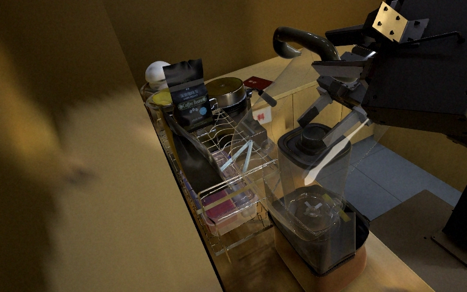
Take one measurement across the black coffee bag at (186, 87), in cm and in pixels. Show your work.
True size ≈ 21.8 cm
Endpoints: (181, 61), (196, 130)
Apparent size = √((196 - 181)² + (130 - 61)²) = 71 px
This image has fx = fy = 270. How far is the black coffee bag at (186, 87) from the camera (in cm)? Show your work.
Distance from the camera = focal length · true size / apparent size = 270 · 21.8 / 71 = 82.9 cm
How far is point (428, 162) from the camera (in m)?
1.818
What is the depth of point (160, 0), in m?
1.554
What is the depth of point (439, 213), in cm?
123.9
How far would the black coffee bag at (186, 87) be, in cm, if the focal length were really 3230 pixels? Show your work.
Distance from the camera = focal length · true size / apparent size = 3230 · 21.8 / 71 = 991.7 cm
